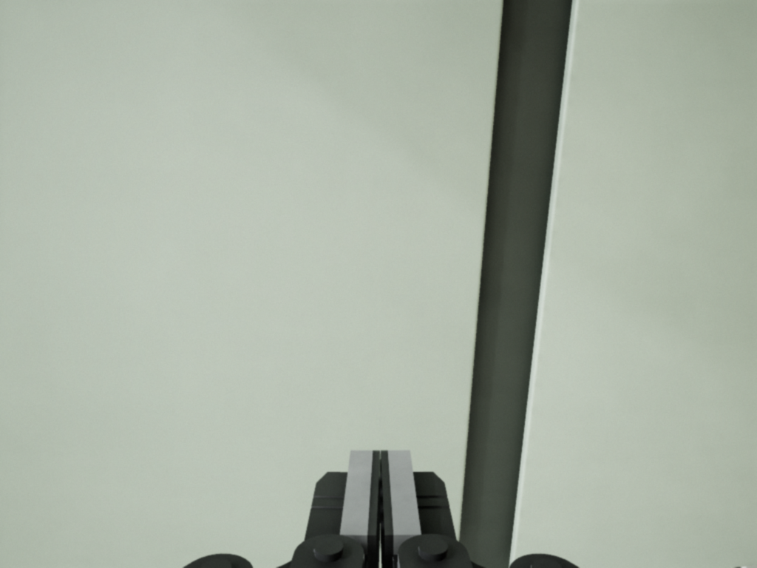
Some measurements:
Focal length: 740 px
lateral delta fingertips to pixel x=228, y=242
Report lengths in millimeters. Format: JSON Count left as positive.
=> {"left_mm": 58}
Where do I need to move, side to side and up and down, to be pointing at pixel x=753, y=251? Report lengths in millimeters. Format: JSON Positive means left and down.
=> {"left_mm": -164, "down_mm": -23}
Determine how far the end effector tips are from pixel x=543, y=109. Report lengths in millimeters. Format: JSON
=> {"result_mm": 184}
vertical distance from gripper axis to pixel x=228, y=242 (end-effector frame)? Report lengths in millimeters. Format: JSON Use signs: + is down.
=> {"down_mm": -34}
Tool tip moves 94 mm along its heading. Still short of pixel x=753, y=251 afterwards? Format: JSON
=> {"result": true}
